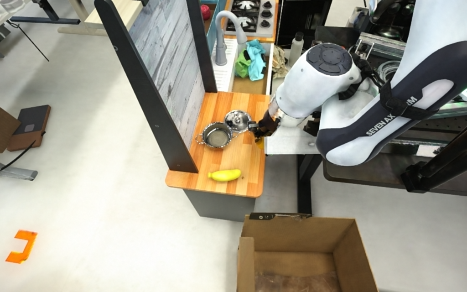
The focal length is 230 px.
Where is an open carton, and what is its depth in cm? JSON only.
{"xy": [322, 242], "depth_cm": 100.0}
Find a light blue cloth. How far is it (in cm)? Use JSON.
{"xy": [259, 65], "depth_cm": 104.1}
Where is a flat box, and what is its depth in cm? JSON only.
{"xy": [27, 132], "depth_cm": 150.0}
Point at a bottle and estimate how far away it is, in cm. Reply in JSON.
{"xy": [294, 58], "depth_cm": 167.9}
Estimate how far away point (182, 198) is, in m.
1.26
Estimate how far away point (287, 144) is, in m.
0.49
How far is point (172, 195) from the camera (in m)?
1.27
